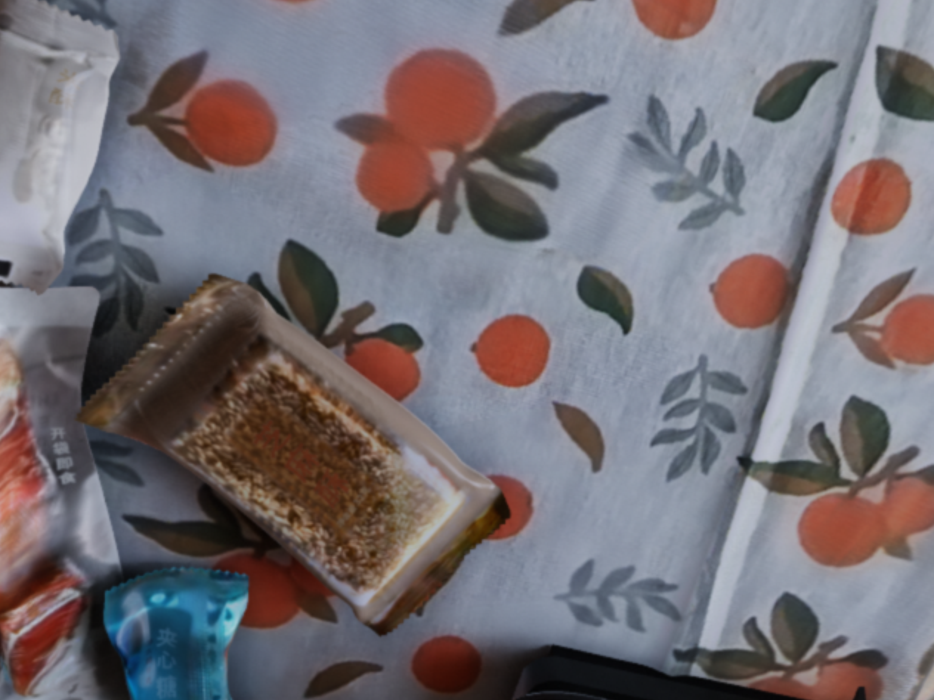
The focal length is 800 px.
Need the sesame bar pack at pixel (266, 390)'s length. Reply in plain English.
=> The estimate for the length of the sesame bar pack at pixel (266, 390) is 10.3 cm.
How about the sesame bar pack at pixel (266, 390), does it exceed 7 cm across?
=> No.
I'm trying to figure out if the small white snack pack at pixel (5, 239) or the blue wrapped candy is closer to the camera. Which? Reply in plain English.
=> Between the small white snack pack at pixel (5, 239) and the blue wrapped candy, the one closer to the camera is the small white snack pack.
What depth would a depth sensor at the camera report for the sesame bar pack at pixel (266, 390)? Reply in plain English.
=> From the lens, the sesame bar pack at pixel (266, 390) is about 20.4 cm away.
